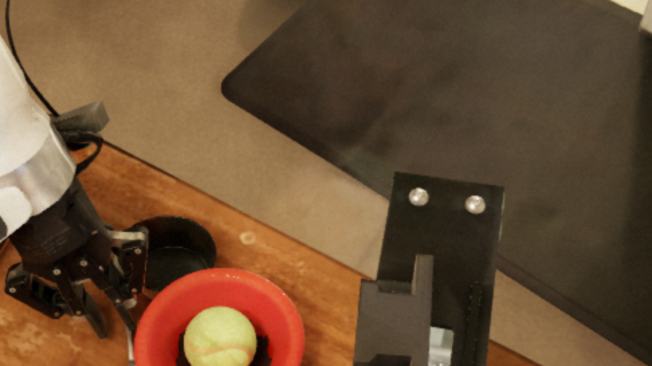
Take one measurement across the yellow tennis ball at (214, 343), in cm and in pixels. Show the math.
Actual size ~ 6.3 cm
Edges: (184, 343), (256, 343)
Size in the image = 256 - 184 = 72 px
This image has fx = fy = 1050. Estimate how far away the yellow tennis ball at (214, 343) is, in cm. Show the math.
Depth = focal length * actual size / size in the image = 1050 * 6.3 / 72 = 91.9 cm
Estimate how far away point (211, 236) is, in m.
0.996
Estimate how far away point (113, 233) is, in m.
0.904
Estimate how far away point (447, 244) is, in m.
0.715
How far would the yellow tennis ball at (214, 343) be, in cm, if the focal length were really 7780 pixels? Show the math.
Depth = focal length * actual size / size in the image = 7780 * 6.3 / 72 = 680.8 cm
